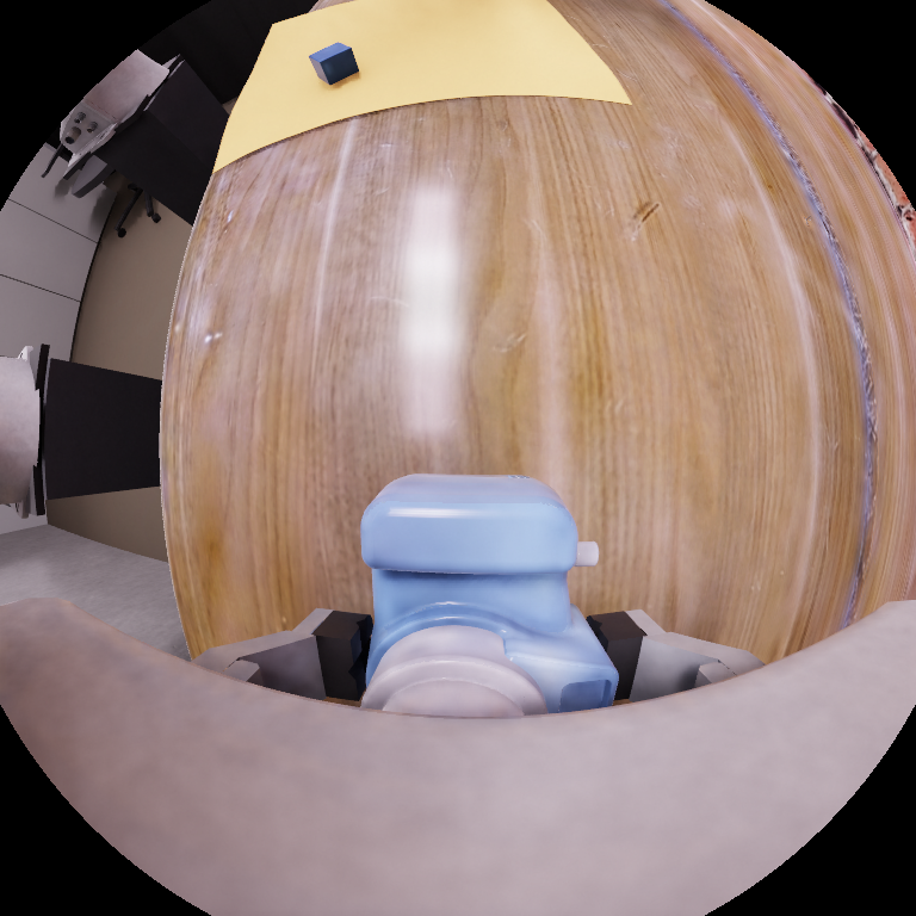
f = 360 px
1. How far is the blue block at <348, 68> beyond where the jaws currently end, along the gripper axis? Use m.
Approx. 0.055 m.
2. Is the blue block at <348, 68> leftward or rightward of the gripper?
Left.
